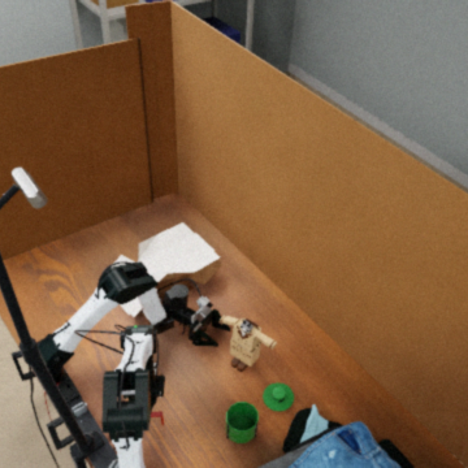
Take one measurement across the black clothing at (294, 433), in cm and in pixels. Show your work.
True size: about 13.4 cm
Endpoints: (288, 452), (305, 408)
Size in pixels = sqrt((305 - 288)^2 + (452 - 408)^2) = 47 px
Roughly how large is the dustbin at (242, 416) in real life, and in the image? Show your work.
True size: about 11.0 cm
Endpoints: (242, 402), (242, 443)
Size in pixels = 443 - 402 = 41 px
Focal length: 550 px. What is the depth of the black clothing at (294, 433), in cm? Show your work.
Distance = focal length * true size / size in pixels = 550 * 13.4 / 47 = 156.8 cm
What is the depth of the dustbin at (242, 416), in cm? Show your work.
Distance = focal length * true size / size in pixels = 550 * 11.0 / 41 = 147.6 cm
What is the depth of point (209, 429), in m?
1.562
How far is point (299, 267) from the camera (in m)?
1.815
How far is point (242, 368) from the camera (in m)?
1.701
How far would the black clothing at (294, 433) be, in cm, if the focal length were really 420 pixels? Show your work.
Distance = focal length * true size / size in pixels = 420 * 13.4 / 47 = 119.7 cm
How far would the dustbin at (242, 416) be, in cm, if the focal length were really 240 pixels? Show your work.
Distance = focal length * true size / size in pixels = 240 * 11.0 / 41 = 64.4 cm
